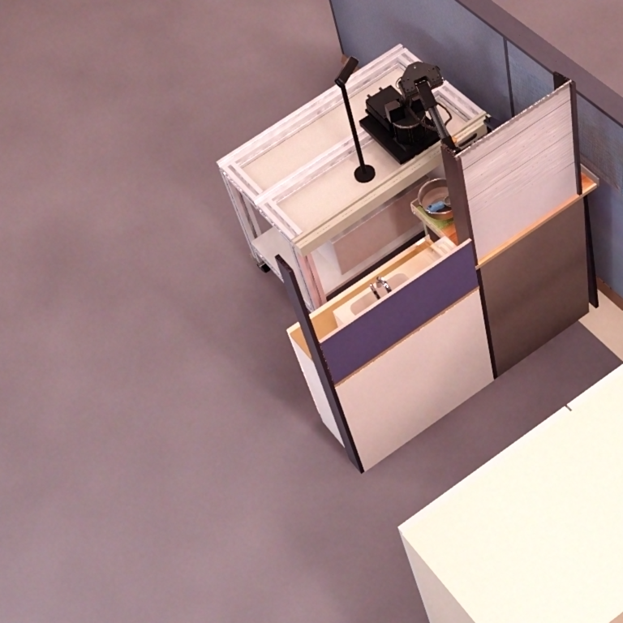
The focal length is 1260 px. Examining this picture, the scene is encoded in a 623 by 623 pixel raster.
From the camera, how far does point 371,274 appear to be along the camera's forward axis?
10.817 ft

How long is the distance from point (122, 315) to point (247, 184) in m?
0.73

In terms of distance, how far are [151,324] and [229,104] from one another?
0.95m

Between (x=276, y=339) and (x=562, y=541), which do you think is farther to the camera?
(x=276, y=339)

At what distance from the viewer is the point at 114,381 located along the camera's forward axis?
3.83m

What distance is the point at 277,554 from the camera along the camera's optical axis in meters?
3.38

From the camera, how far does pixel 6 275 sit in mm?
4176

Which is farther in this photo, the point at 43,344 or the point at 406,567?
the point at 43,344

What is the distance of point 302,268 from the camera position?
134.57 inches

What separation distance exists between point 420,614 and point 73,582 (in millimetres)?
961

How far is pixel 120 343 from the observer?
3.91 meters

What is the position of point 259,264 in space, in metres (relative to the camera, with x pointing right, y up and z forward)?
(-0.158, 0.143, 3.869)

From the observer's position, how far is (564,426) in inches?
103.21

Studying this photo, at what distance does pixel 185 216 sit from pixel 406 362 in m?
1.22

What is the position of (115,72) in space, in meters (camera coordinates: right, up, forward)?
(-0.722, 0.881, 4.662)

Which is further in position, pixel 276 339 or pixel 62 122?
pixel 62 122

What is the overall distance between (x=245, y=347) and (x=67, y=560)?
0.81 m

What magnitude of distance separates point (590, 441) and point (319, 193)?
46.71 inches

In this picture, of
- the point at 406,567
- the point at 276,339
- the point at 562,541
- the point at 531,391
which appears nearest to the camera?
the point at 562,541

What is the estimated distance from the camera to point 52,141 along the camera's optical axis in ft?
14.81

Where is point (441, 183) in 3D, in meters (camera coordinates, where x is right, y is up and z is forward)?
(0.337, 0.331, 3.275)

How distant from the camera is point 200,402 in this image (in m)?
3.72

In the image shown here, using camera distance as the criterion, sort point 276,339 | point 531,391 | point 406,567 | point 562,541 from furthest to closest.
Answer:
point 276,339, point 531,391, point 406,567, point 562,541
